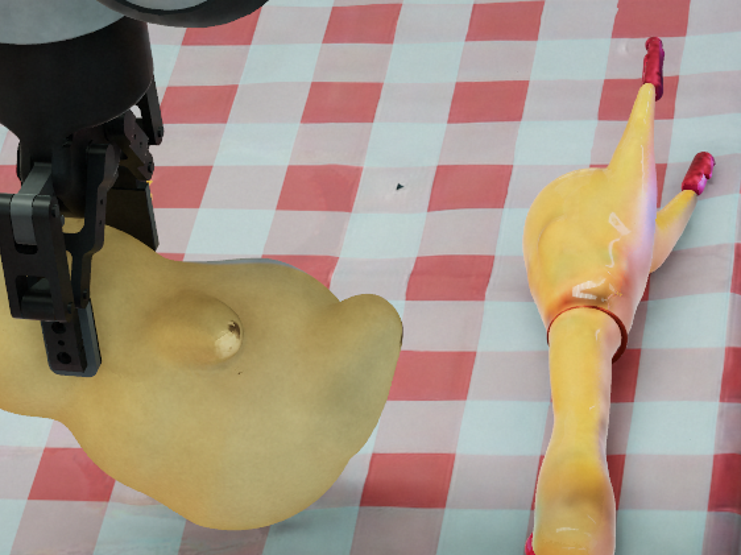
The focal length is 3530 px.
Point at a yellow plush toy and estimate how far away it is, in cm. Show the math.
Pixel: (203, 371)
Opposite edges: (118, 480), (192, 261)
Apparent size = sqrt((192 - 118)**2 + (480 - 261)**2) = 231 px
Actual size ~ 10.1 cm
Depth = focal length * actual size / apparent size = 3530 * 10.1 / 231 = 154.3 cm
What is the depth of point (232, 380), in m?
1.500
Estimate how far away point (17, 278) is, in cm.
145.6
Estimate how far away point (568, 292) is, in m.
1.671
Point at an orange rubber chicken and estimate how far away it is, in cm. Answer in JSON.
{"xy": [591, 233], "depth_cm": 168.8}
